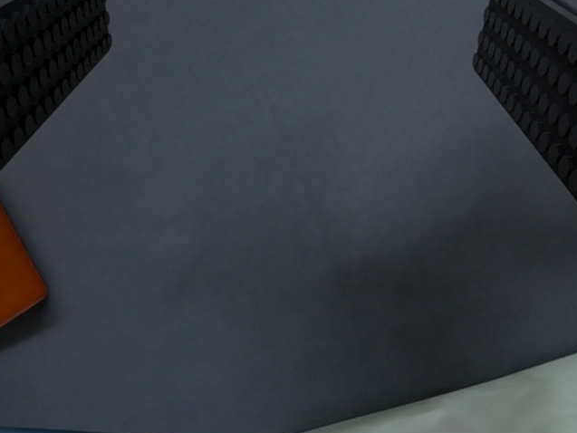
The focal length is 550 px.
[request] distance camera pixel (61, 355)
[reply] about 32.8 cm
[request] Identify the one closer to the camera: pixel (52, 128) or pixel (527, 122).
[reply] pixel (527, 122)
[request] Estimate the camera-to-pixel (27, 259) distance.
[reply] about 31.4 cm
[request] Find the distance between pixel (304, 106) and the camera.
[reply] about 30.4 cm
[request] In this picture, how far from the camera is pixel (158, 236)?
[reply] about 31.6 cm
